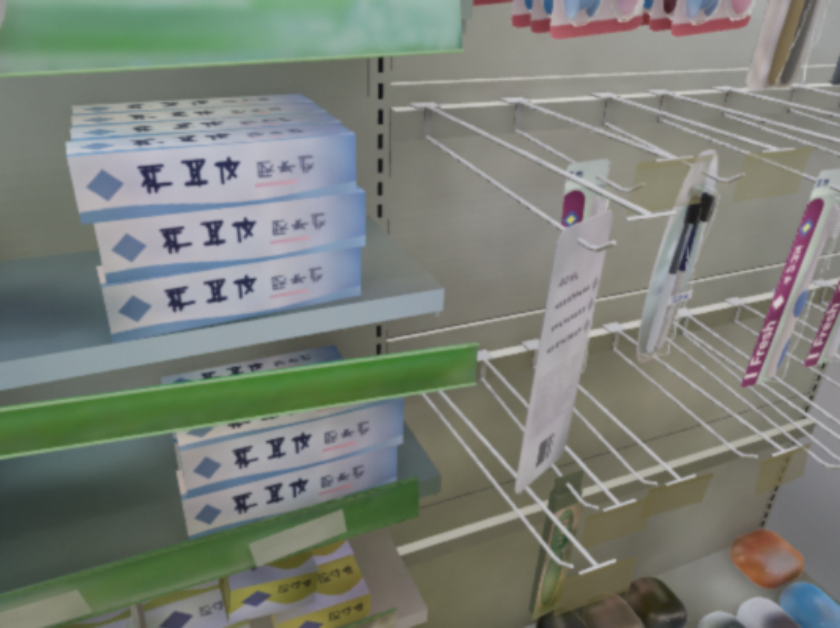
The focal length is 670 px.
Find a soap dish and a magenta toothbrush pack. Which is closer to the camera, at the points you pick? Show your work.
Soap dish: pixel (784, 562), depth ≈ 134.4 cm
Magenta toothbrush pack: pixel (773, 339), depth ≈ 70.2 cm
Comparison: 70.2 < 134.4
Closer to the camera: magenta toothbrush pack
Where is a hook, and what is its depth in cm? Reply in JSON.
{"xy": [755, 169], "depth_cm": 56.1}
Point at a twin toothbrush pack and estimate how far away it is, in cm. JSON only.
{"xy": [664, 277], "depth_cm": 69.0}
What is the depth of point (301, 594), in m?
0.70
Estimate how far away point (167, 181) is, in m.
0.46
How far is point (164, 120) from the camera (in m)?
0.52
